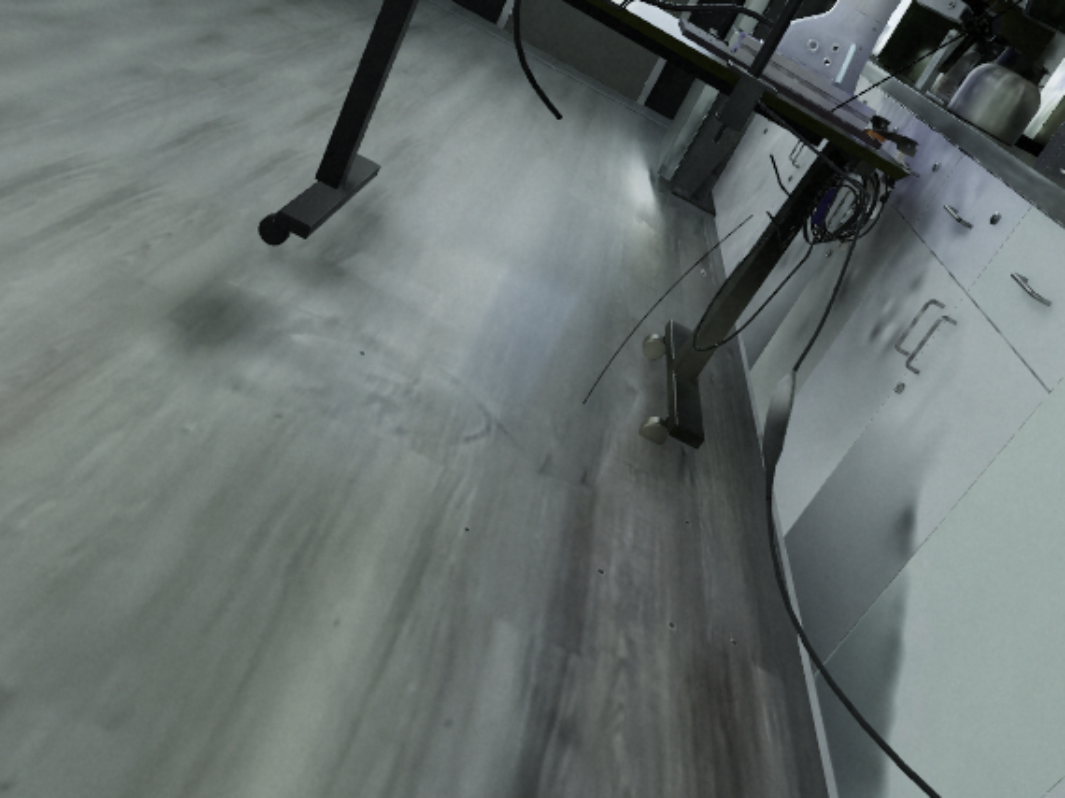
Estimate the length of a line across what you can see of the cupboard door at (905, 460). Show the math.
Actual span ~ 54.7 cm
Edge pixels: (796, 593), (1006, 340)
Span in the image = sqrt((1006 - 796)**2 + (593 - 340)**2) = 329 px
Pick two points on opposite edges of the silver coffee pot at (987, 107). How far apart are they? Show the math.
Actual span ~ 16.4 cm
Edge pixels: (968, 73), (1036, 112)
Span in the image = sqrt((1036 - 968)**2 + (112 - 73)**2) = 78 px
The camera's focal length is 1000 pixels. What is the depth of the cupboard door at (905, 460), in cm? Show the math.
Distance from the camera = focal length * actual span / span in the image = 1000 * 54.7 / 329 = 166.3 cm
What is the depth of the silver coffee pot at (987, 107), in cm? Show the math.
Distance from the camera = focal length * actual span / span in the image = 1000 * 16.4 / 78 = 210.3 cm
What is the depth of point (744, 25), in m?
4.08
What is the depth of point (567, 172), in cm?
386.0
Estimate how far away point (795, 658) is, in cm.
177.6
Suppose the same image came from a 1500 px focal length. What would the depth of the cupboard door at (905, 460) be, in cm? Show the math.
Distance from the camera = focal length * actual span / span in the image = 1500 * 54.7 / 329 = 249.4 cm
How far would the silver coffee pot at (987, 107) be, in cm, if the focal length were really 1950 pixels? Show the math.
Distance from the camera = focal length * actual span / span in the image = 1950 * 16.4 / 78 = 410.0 cm
